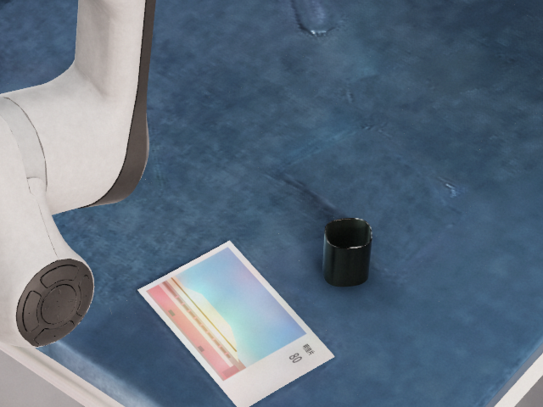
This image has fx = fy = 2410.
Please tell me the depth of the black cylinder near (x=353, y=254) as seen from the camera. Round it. 6 ft
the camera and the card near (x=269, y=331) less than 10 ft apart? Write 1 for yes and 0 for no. 1
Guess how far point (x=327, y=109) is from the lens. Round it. 7 ft
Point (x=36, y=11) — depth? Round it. 7 ft
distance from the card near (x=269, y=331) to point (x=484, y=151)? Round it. 1 ft
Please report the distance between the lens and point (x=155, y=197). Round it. 7 ft
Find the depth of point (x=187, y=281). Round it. 6 ft
